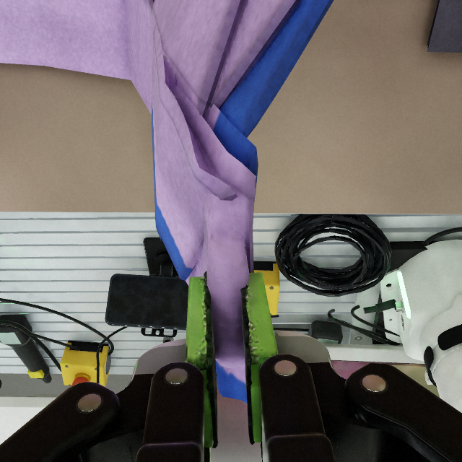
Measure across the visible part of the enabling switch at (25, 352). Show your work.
Real size ≈ 3.6 cm
Opposite edges: (19, 358), (35, 344)
Apparent size = √((35 - 19)² + (358 - 344)²) = 21 px
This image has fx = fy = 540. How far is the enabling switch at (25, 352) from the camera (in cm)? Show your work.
Depth = focal length × real size / apparent size = 540 × 3.6 / 21 = 92.6 cm
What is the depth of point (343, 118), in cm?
48.5
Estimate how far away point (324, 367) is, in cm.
12.6
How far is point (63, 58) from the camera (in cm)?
44.2
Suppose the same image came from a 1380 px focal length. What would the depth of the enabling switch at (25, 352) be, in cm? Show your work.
Depth = focal length × real size / apparent size = 1380 × 3.6 / 21 = 236.6 cm
